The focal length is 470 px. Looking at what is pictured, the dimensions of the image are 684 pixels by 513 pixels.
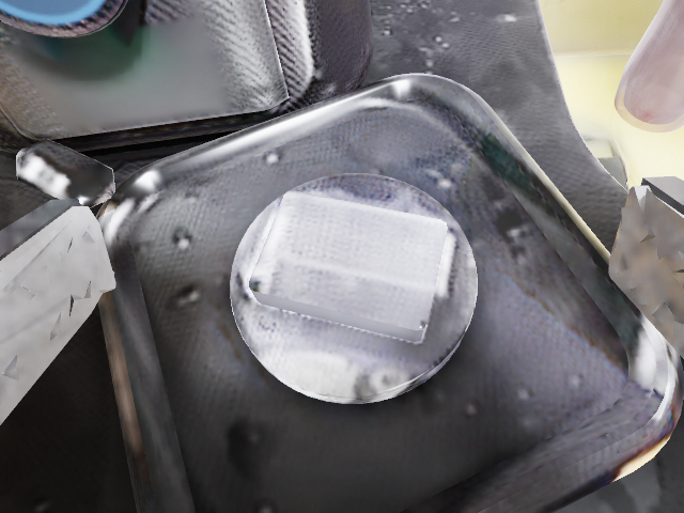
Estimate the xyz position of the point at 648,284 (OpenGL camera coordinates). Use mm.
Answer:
(40, -4, -62)

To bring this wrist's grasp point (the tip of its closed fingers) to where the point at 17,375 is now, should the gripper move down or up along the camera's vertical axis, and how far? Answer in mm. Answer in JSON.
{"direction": "down", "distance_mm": 17}

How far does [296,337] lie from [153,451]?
4.0 cm

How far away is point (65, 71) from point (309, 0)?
8.1 centimetres

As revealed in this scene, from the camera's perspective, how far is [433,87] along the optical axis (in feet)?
0.497

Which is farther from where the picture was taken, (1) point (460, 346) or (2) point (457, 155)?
(2) point (457, 155)

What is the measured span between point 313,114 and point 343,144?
14 millimetres

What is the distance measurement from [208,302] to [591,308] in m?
0.098

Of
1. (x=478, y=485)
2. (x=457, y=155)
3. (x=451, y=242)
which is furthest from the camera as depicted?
(x=457, y=155)

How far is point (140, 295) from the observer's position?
12.6 cm

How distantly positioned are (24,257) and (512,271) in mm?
106

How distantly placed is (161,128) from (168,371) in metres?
0.103

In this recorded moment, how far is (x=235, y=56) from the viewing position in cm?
15.2

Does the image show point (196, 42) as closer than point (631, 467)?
No

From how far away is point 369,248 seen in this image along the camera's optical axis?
11.0 centimetres

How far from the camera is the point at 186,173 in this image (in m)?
0.144

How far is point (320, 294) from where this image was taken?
10.5 centimetres

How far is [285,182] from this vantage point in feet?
0.465

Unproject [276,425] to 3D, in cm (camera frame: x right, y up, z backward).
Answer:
(-1.5, -3.9, -10.9)

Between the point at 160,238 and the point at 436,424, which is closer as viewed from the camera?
the point at 436,424

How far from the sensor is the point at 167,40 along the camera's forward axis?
145 millimetres

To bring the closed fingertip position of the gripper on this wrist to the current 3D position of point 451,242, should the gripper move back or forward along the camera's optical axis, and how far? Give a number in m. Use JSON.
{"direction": "forward", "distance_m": 0.048}

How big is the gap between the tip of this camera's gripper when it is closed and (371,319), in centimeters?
3.5

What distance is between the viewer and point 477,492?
9.8cm

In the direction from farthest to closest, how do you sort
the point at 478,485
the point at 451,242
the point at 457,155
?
the point at 457,155
the point at 451,242
the point at 478,485

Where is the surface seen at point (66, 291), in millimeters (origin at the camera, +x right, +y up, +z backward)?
(-39, -5, -66)

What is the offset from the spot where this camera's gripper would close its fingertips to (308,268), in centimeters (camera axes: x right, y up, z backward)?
(-0.9, -0.5, -3.6)
